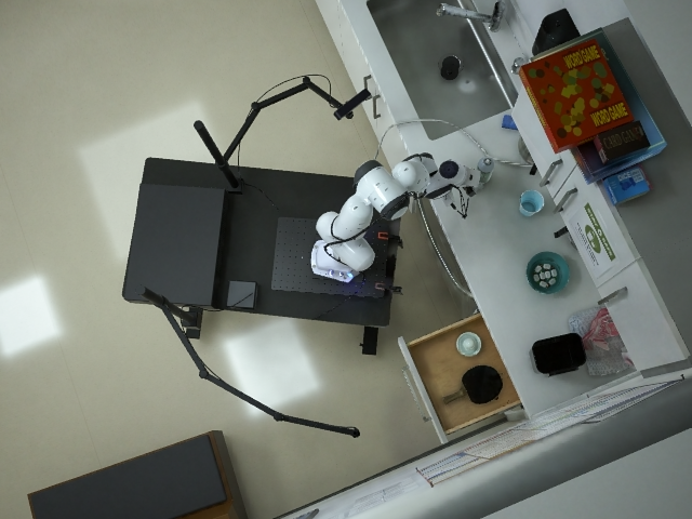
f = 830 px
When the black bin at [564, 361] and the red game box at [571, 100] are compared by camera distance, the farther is the black bin.
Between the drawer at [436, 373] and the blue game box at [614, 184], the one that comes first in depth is the blue game box.
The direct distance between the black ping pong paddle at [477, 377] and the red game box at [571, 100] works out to 1.40 m.
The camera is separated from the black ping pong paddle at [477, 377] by 3.40 m.
